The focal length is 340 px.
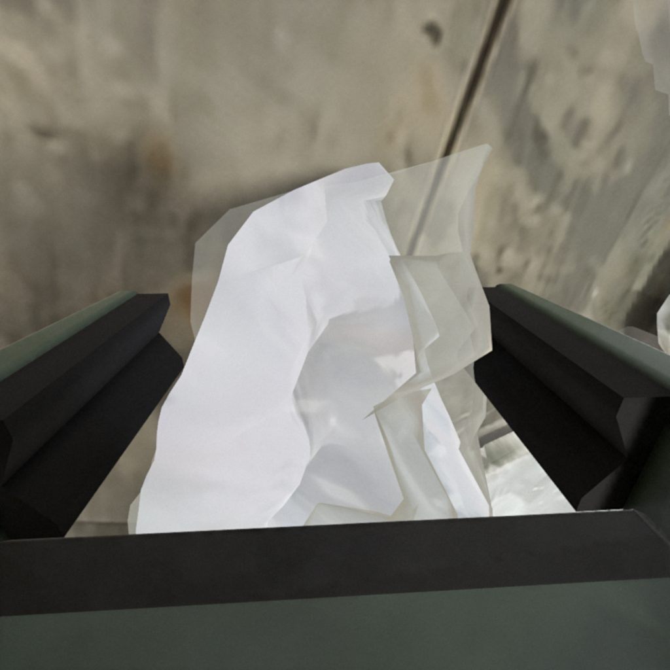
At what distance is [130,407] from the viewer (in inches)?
2.71

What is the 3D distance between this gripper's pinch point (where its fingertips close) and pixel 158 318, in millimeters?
45

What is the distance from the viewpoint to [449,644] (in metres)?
0.02

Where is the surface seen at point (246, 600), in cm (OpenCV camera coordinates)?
(-0.6, 1.7, 2.2)

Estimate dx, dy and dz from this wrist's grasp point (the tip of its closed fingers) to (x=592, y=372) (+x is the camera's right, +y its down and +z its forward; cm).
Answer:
(4.2, 1.3, -5.5)

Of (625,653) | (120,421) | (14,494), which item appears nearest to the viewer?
(625,653)

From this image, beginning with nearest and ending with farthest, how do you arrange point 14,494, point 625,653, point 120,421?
point 625,653 → point 14,494 → point 120,421

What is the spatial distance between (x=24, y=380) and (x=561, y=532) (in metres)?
0.07

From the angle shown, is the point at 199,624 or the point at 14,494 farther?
the point at 14,494

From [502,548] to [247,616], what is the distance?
1.8 cm

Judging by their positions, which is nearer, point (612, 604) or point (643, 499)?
point (612, 604)

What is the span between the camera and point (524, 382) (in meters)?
0.07

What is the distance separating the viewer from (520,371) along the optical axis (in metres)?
0.07

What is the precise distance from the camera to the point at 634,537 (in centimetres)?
2.6

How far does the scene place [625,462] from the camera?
0.160 feet

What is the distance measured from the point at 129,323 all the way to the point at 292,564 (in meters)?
0.06

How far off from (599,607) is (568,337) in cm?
4.9

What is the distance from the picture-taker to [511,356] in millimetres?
77

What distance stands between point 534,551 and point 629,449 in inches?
1.39

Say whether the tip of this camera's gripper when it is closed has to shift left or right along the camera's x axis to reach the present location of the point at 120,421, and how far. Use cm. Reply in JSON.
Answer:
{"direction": "left", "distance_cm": 3.7}

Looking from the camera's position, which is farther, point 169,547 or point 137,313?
point 137,313

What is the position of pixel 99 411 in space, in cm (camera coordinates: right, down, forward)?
(-4.3, 1.4, 6.2)

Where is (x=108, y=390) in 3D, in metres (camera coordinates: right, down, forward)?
(-0.044, 0.011, 0.066)

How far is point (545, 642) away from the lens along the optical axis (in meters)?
0.02

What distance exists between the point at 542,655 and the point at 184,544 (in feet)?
0.08

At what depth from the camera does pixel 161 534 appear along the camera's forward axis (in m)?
0.03
